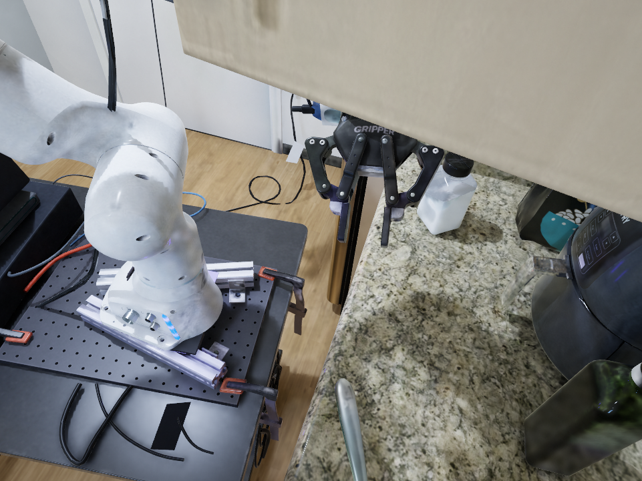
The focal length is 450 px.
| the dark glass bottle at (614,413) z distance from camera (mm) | 495 |
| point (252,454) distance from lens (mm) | 1406 |
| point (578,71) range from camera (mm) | 148 |
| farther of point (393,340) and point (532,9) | point (393,340) |
